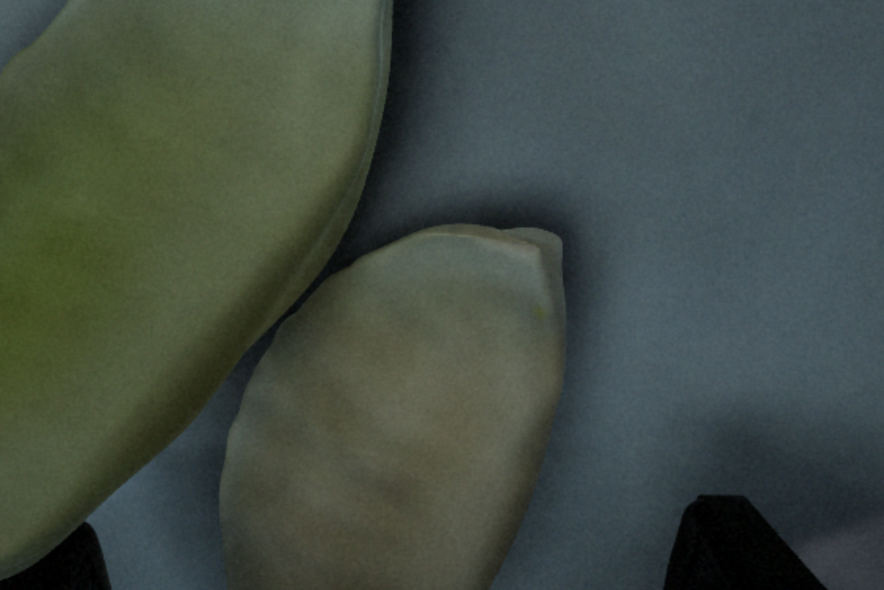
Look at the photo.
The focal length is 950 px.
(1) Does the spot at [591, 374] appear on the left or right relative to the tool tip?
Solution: right
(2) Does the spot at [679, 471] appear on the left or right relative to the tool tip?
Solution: right
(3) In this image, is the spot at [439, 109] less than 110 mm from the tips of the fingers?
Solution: Yes
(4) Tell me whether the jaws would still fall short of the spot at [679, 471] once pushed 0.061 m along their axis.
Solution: No
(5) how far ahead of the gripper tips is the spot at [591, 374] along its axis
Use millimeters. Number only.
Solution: 24
